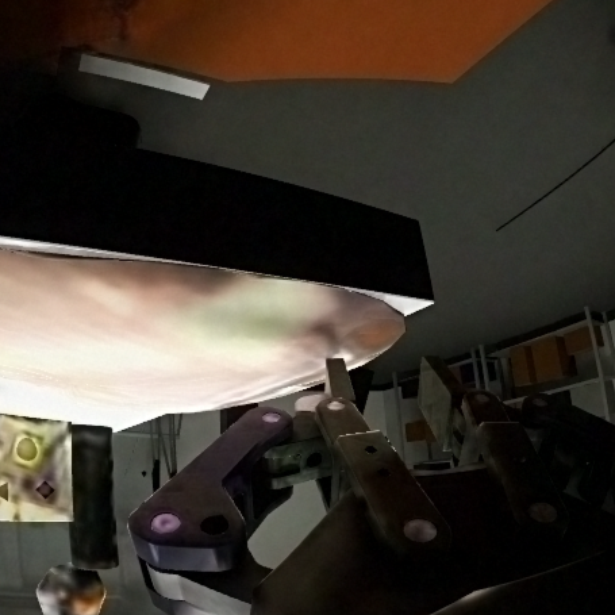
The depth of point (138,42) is 64 centimeters.
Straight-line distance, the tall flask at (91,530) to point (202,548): 60 centimeters.
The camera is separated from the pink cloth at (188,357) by 16 centimeters.
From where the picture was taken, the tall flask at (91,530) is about 52 centimeters away.
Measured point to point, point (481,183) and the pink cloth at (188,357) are 126 centimeters apart.
